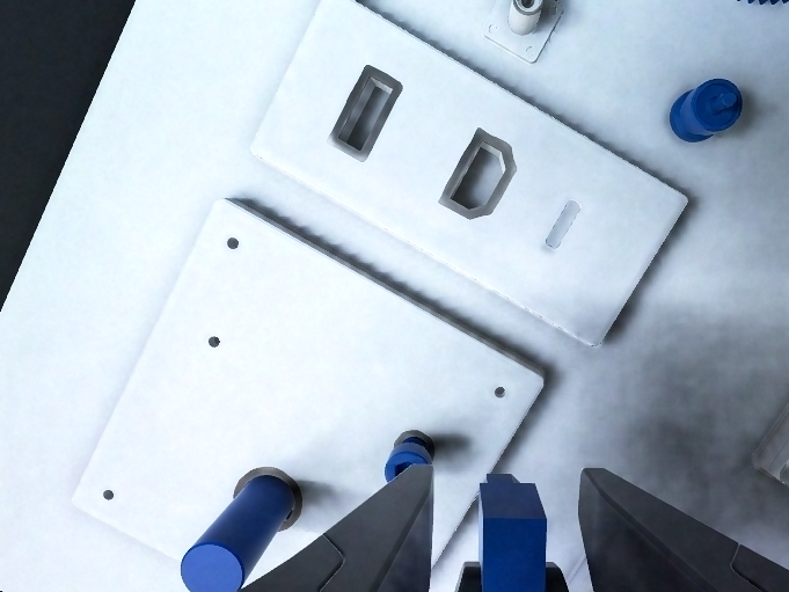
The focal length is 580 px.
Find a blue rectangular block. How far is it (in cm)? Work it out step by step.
Position in the image: (504, 520)
Edge pixels: (478, 546), (545, 546)
Span in the image = 545 − 478 = 67 px
Actual span ≈ 1.3 cm
Distance = focal length × actual span / span in the image = 580 × 1.3 / 67 = 11.3 cm
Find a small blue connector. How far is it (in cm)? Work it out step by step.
Position in the image: (725, 108)
Edge pixels: (694, 89), (717, 132)
Span in the image = √((717 − 694)² + (132 − 89)²) = 49 px
Actual span ≈ 1.3 cm
Distance = focal length × actual span / span in the image = 580 × 1.3 / 49 = 15.4 cm
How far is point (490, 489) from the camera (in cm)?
12.1
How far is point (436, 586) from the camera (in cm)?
19.4
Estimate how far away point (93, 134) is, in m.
0.17
